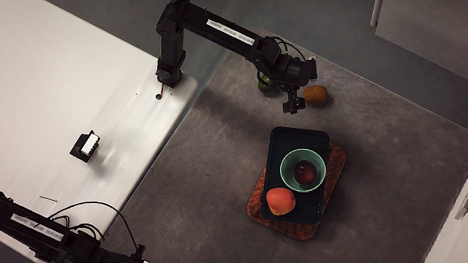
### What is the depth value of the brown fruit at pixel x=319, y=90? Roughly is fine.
2.2 m

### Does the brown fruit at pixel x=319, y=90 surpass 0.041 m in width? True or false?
True

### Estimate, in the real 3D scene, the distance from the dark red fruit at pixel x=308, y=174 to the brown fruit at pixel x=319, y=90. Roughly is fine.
0.3 m

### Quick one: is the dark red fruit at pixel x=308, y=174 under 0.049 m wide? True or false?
False

